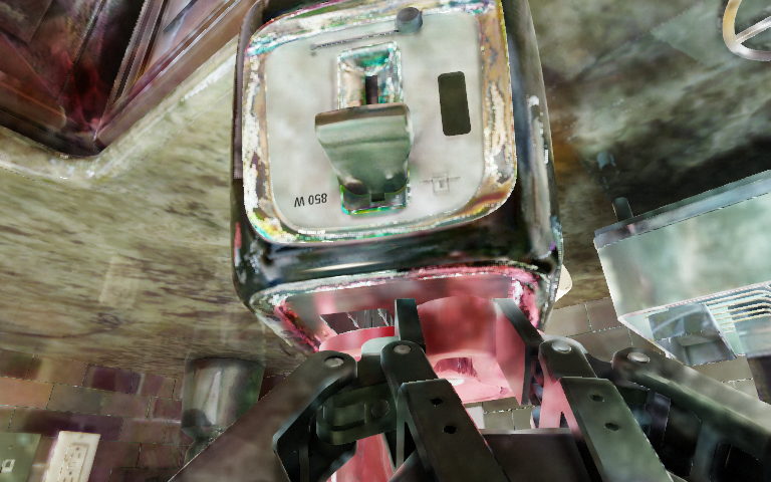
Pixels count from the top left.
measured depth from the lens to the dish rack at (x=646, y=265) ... 37.0 centimeters
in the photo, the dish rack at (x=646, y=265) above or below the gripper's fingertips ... above
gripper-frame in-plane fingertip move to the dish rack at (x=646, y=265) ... right by 19.5 centimeters, then down by 4.1 centimeters
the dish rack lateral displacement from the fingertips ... right by 19.5 centimeters
